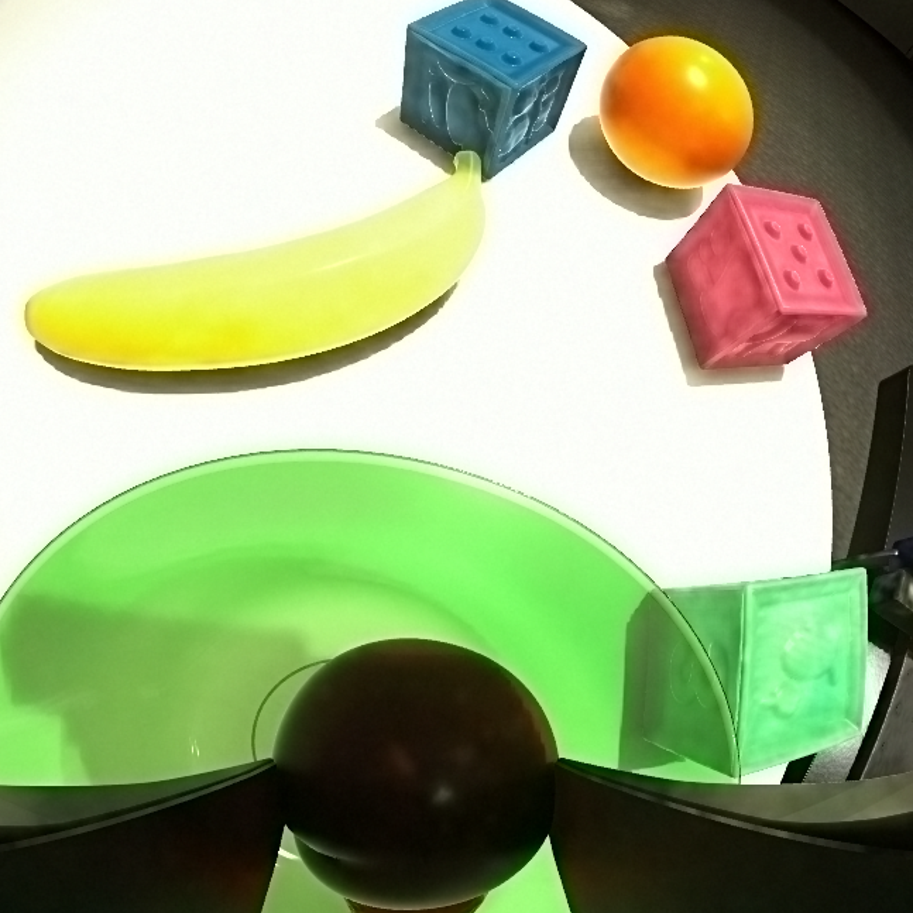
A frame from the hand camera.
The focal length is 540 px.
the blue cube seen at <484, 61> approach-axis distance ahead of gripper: 135 millimeters
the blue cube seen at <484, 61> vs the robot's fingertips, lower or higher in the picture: higher
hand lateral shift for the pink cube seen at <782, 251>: 134 millimeters to the right
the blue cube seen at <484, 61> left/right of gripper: right
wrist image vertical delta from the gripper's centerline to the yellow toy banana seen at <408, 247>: 94 millimeters up
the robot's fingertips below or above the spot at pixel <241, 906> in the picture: above
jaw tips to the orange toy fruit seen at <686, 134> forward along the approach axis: 132 millimeters
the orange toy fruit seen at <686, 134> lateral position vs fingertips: 109 millimeters to the right
